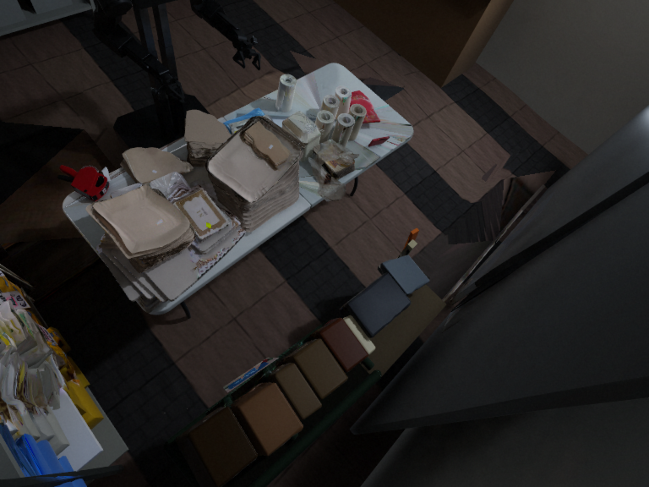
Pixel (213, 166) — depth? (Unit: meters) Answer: Pixel (213, 166) has a depth from the camera of 1.68 m.
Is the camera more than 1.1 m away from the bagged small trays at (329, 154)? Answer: Yes.
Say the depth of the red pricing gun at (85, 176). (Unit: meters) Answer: The red pricing gun at (85, 176) appears at a camera distance of 1.79 m.
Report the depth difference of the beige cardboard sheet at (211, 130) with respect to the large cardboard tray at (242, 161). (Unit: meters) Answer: Along the optical axis, the beige cardboard sheet at (211, 130) lies beyond the large cardboard tray at (242, 161) by 0.27 m.
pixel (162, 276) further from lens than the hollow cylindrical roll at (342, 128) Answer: No.
